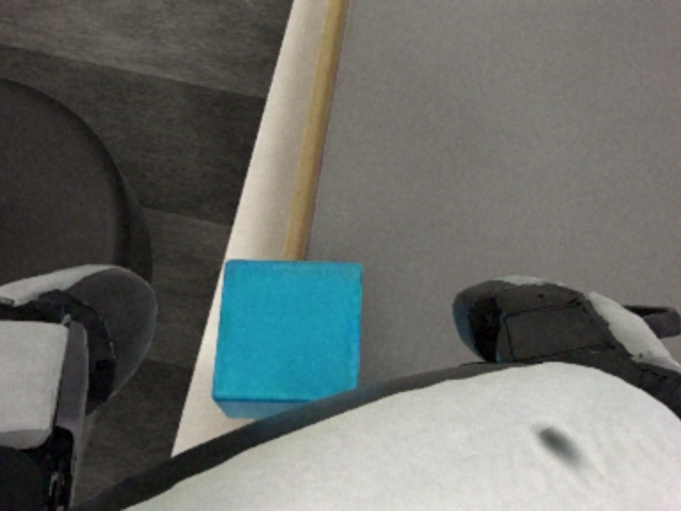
### Give the 3D distance separating the blue cube at (273, 346) and pixel (116, 219). Use inches. Leave out the unit.
27.6

### Report the depth value at the blue cube at (273, 346). Use inches. Leave out the unit.
8.0

### Find the distance between pixel (382, 22) and the camera. Use inches. Leave out the unit.
11.1

### Camera-to-pixel (350, 11) range? Use inches. Leave out the unit.
11.2

### Tell me the distance from the viewpoint to pixel (495, 222). Use inches. Leave out the unit.
10.2

